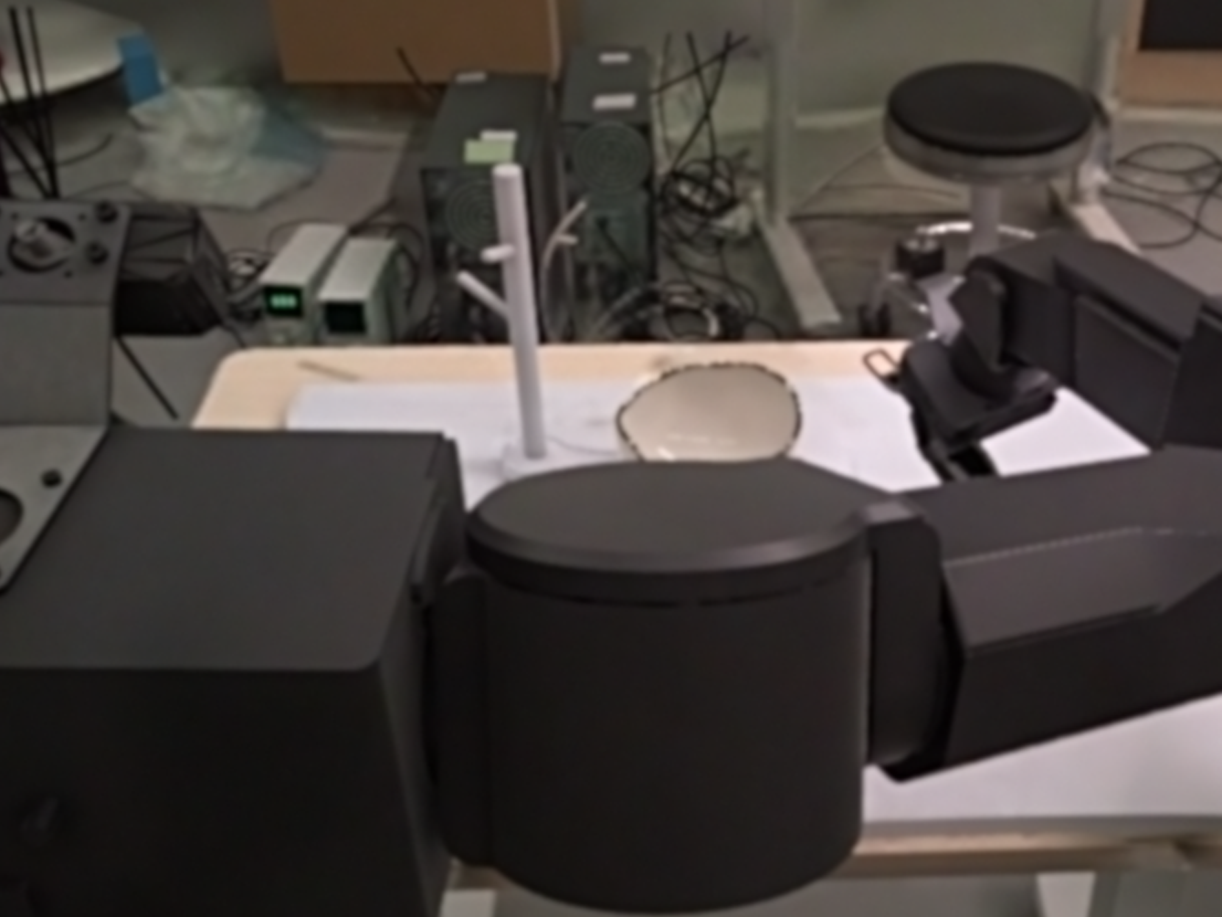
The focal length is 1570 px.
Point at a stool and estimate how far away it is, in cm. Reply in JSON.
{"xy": [988, 129], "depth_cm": 234.8}
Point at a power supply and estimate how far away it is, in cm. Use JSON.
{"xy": [370, 272], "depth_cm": 267.6}
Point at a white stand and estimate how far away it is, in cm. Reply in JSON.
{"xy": [524, 449], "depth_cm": 124.4}
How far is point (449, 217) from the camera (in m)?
2.385
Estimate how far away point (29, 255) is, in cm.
49.0
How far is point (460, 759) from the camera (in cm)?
45.1
